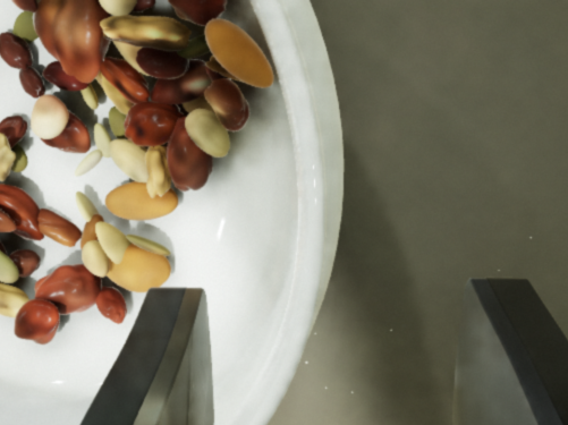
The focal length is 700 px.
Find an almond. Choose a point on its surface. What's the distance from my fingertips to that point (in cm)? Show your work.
Where the fingertips would meet: at (335, 353), depth ≈ 8.9 cm
Almond: at (136, 196), depth ≈ 17.1 cm
Forward = object depth − fingertip depth = 17.1 − 8.9 = 8.2 cm
Right of the fingertips ≈ -4.7 cm
Down from the fingertips ≈ -2.4 cm
Total distance = √(forward² + right² + down²) = √(8.2² + (-4.7)² + (-2.4)²) = 9.8 cm
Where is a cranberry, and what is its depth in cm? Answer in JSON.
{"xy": [37, 320], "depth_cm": 17.7}
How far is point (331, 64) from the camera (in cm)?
17.0
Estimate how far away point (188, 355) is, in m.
0.07
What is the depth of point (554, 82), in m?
0.16
